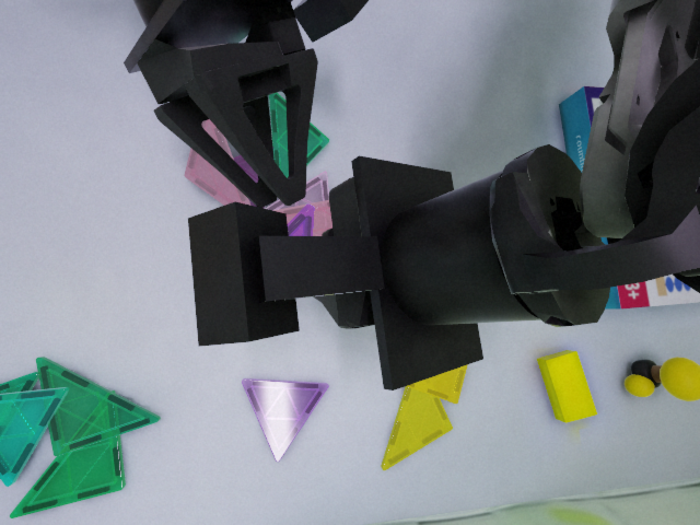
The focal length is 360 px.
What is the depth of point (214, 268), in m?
0.112
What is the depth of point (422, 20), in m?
0.370
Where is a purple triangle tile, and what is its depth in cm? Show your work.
Position in the image: (292, 407)
Endpoints: (281, 458), (285, 380)
Apparent size = √((285 − 281)² + (458 − 380)²) = 78 px
Real size ≈ 6.0 cm
Depth = focal length × real size / apparent size = 360 × 6.0 / 78 = 27.7 cm
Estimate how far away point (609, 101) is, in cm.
10.7
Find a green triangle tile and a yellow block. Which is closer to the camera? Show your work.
Green triangle tile: at (66, 476), depth ≈ 25.7 cm
Yellow block: at (573, 383), depth ≈ 33.6 cm
Comparison: 25.7 < 33.6
Closer to the camera: green triangle tile
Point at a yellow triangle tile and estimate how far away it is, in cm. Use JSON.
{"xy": [415, 429], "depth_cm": 31.0}
